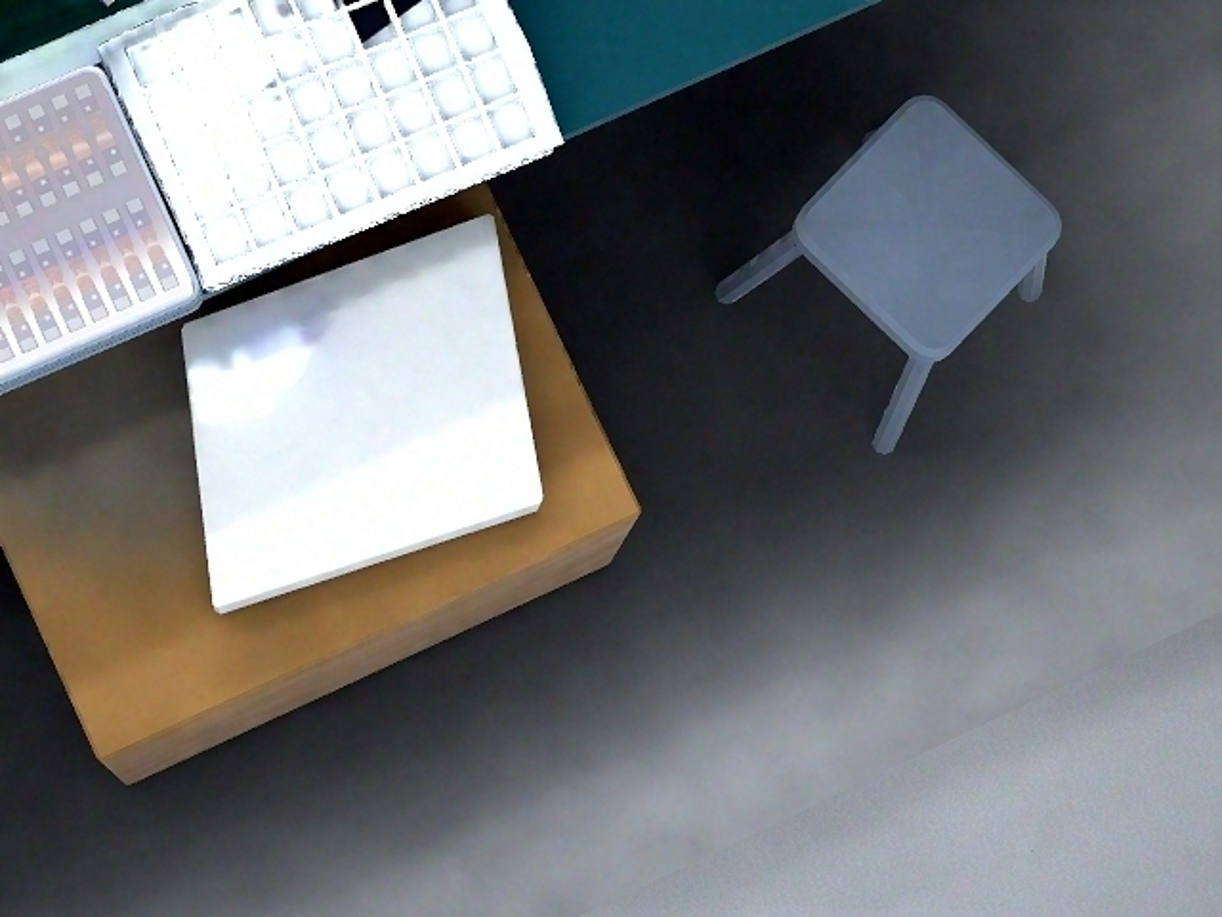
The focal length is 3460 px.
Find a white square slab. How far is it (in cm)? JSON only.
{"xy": [392, 407], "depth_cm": 442.1}
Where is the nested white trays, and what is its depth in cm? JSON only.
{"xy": [272, 184], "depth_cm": 424.5}
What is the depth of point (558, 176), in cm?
511.0
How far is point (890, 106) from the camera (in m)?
5.17
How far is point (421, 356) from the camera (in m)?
4.43
